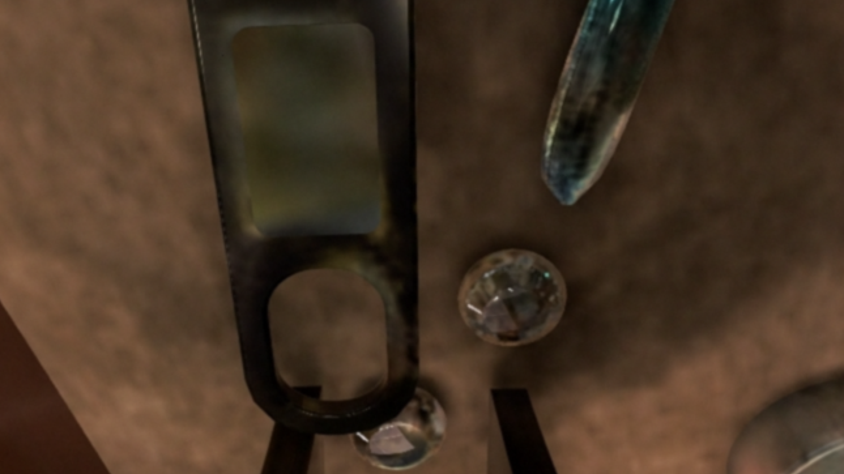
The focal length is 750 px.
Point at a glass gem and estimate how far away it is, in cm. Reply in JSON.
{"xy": [514, 291], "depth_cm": 12.3}
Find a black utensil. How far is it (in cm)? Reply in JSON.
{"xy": [311, 173], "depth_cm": 8.0}
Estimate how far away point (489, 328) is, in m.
0.127
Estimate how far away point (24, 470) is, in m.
0.156
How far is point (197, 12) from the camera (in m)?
0.072
